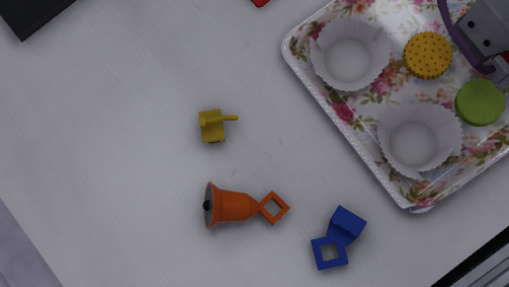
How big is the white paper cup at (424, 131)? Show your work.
Real size: about 7.4 cm
Edge pixels: (386, 158), (453, 112)
Apparent size = sqrt((453 - 386)^2 + (158 - 112)^2) = 81 px
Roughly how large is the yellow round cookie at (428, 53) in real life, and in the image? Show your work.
Real size: about 4.7 cm
Edge pixels: (413, 75), (441, 35)
Apparent size = sqrt((441 - 413)^2 + (75 - 35)^2) = 49 px
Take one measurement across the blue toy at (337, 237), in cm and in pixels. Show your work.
Real size: about 6.2 cm
Edge pixels: (318, 270), (353, 213)
Apparent size = sqrt((353 - 318)^2 + (270 - 213)^2) = 67 px
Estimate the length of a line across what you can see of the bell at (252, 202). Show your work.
Real size: about 7.8 cm
Edge pixels: (202, 206), (283, 201)
Apparent size = sqrt((283 - 202)^2 + (206 - 201)^2) = 81 px
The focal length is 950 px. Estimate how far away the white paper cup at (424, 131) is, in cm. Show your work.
Distance from the camera = focal length * real size / apparent size = 950 * 7.4 / 81 = 86.8 cm
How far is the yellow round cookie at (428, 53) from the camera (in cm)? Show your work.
Distance from the camera = focal length * real size / apparent size = 950 * 4.7 / 49 = 91.1 cm
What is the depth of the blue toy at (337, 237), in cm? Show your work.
Distance from the camera = focal length * real size / apparent size = 950 * 6.2 / 67 = 87.9 cm
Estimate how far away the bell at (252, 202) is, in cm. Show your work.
Distance from the camera = focal length * real size / apparent size = 950 * 7.8 / 81 = 91.5 cm
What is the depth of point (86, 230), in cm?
92.0
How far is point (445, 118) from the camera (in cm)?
88.0
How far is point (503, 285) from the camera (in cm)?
87.9
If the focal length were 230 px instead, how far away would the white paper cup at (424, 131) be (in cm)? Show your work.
Distance from the camera = focal length * real size / apparent size = 230 * 7.4 / 81 = 21.0 cm
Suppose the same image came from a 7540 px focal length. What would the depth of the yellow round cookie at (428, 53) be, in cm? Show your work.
Distance from the camera = focal length * real size / apparent size = 7540 * 4.7 / 49 = 723.2 cm
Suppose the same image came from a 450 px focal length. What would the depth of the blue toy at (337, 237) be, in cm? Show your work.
Distance from the camera = focal length * real size / apparent size = 450 * 6.2 / 67 = 41.6 cm
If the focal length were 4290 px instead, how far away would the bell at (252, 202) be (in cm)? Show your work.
Distance from the camera = focal length * real size / apparent size = 4290 * 7.8 / 81 = 413.1 cm
